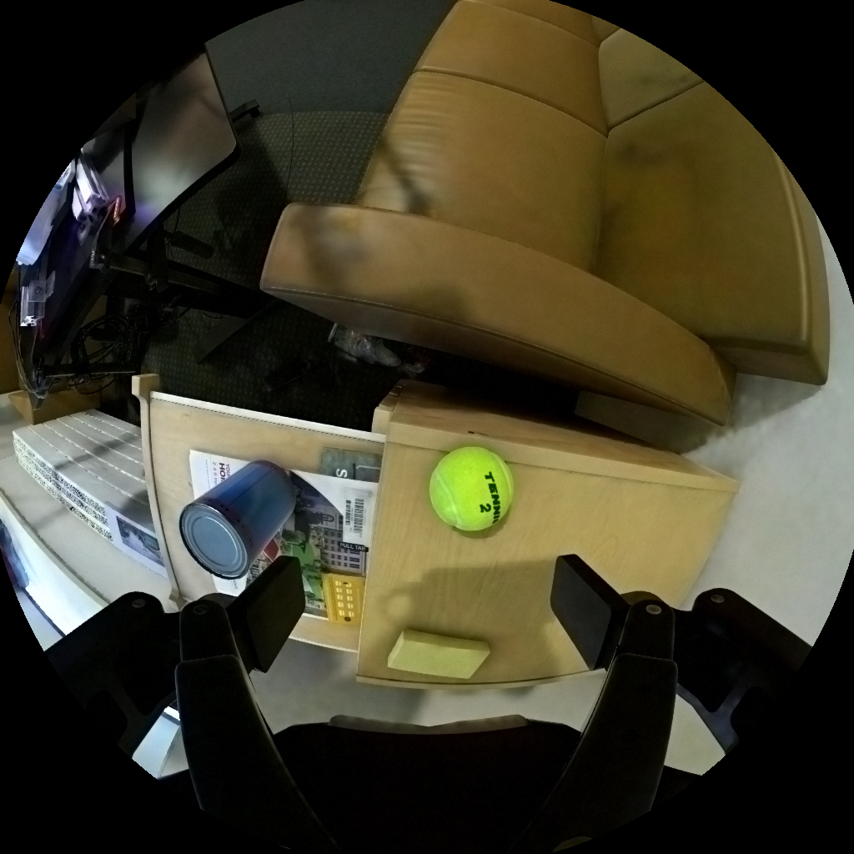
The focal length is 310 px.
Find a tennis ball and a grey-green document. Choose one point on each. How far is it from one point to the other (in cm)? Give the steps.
Tennis ball: pixel (469, 472), depth ≈ 21.0 cm
Grey-green document: pixel (355, 468), depth ≈ 29.9 cm
Gap across the image ≈ 10.1 cm
Depth gap = 29.9 − 21.0 = 8.9 cm
Total distance = √(gap across the image² + depth gap²) = √(10.1² + 8.9²) = 13.5 cm
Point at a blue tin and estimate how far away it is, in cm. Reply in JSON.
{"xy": [233, 505], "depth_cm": 20.1}
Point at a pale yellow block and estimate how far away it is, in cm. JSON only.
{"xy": [450, 656], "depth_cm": 30.0}
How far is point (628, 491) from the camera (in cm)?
28.5
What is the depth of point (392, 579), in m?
0.293
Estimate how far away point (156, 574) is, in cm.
43.2
